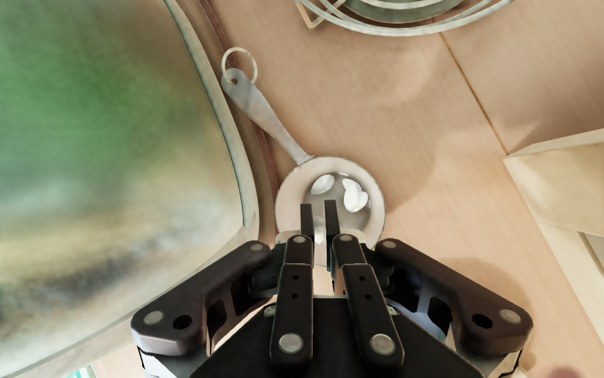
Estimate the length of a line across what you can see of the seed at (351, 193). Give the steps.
Actual size ≈ 1.9 cm
Edge pixels: (351, 183), (351, 210)
Apparent size = 210 - 183 = 27 px
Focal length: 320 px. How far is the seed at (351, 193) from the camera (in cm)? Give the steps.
Depth = focal length × actual size / apparent size = 320 × 1.9 / 27 = 22.5 cm
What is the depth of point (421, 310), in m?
0.125
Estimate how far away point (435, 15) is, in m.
0.205
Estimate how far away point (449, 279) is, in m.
0.116
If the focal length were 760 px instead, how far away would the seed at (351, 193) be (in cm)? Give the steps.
Depth = focal length × actual size / apparent size = 760 × 1.9 / 27 = 53.5 cm
